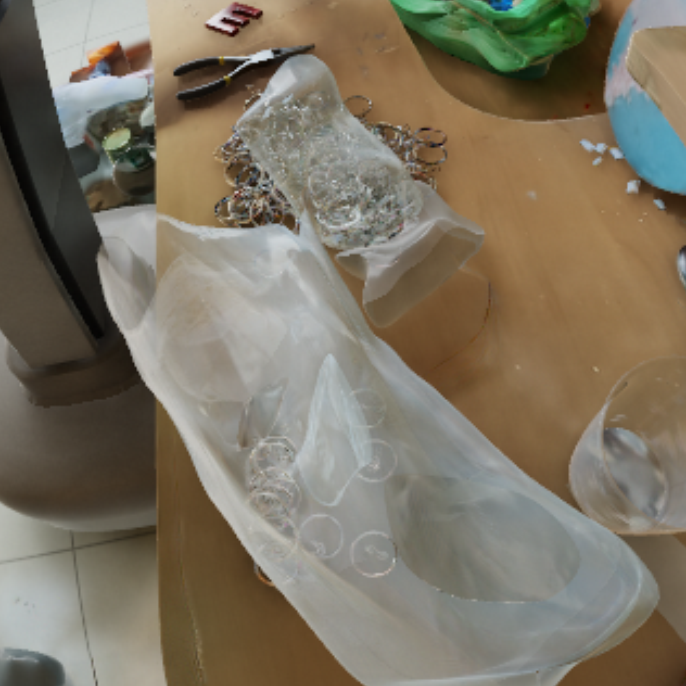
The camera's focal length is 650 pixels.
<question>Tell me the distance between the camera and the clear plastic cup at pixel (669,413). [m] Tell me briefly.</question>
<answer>Roughly 0.31 meters.</answer>
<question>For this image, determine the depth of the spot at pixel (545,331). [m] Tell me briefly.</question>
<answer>Depth: 0.38 meters.</answer>
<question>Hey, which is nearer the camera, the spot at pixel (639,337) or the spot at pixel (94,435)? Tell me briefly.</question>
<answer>Should be the spot at pixel (639,337).</answer>
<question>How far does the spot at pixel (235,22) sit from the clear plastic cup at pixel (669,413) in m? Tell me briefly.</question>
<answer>0.51 meters</answer>
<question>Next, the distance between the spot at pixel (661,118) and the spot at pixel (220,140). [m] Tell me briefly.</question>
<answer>Just about 0.33 meters.</answer>
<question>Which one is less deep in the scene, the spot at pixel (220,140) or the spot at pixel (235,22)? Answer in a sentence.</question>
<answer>Pretty sure it's the spot at pixel (220,140).</answer>
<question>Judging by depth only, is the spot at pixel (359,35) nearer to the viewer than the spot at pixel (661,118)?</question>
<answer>No</answer>
